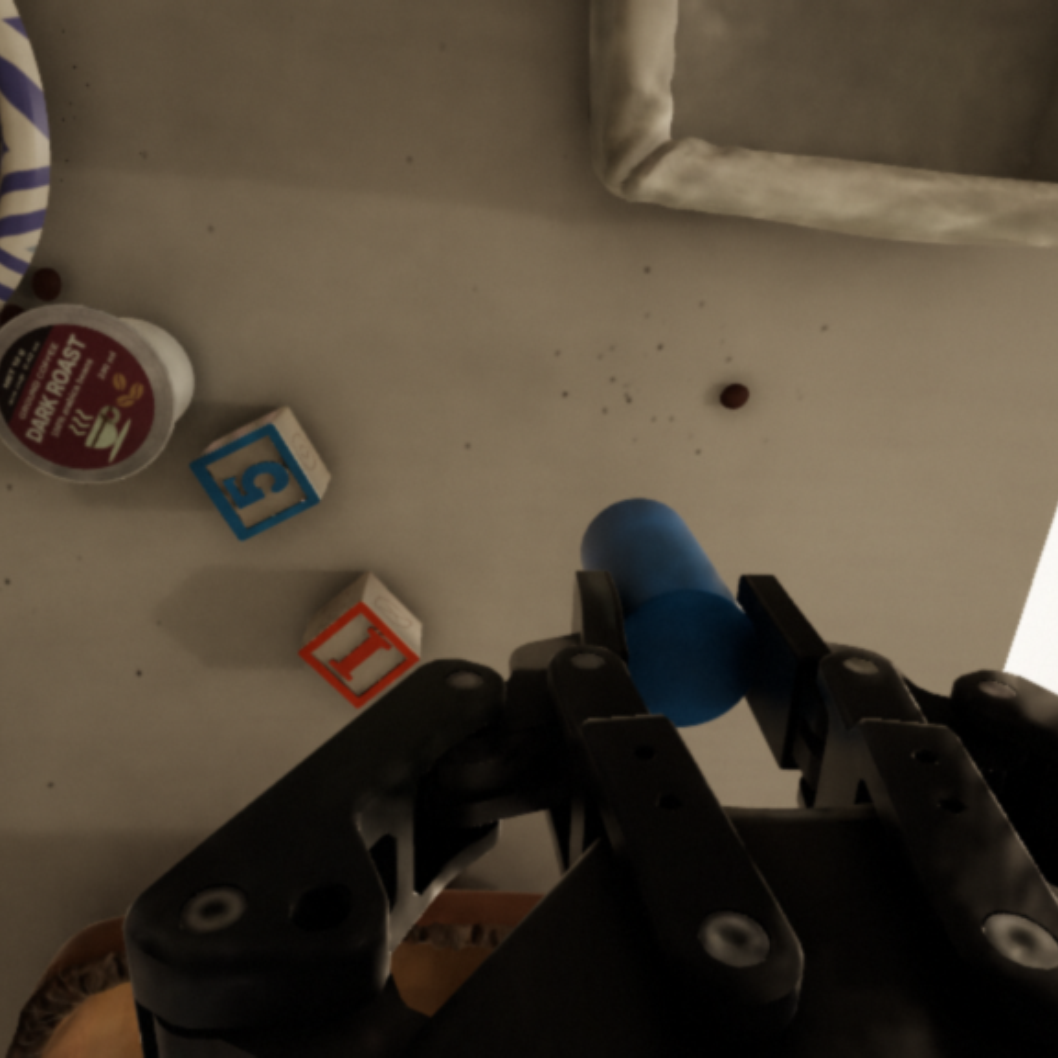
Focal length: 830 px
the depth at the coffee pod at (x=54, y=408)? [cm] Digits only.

22.9

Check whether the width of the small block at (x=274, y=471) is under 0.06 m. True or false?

true

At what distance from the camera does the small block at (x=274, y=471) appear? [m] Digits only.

0.259

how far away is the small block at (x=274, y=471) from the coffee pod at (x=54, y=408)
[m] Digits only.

0.061

